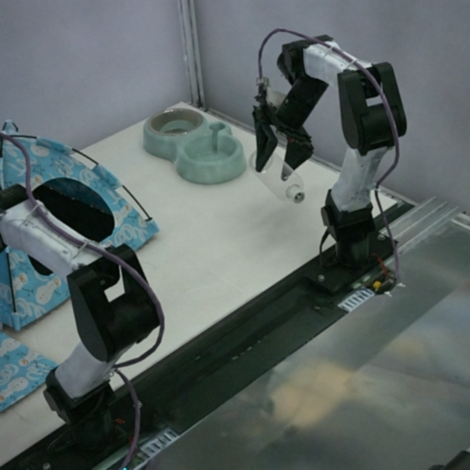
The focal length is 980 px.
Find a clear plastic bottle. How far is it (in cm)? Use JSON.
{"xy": [279, 175], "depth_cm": 182.8}
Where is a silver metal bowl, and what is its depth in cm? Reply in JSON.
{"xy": [156, 122], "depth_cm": 234.4}
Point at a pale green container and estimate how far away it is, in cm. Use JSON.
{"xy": [204, 163], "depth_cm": 215.9}
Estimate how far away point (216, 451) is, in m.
1.536
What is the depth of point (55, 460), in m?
1.503
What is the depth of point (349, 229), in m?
1.851
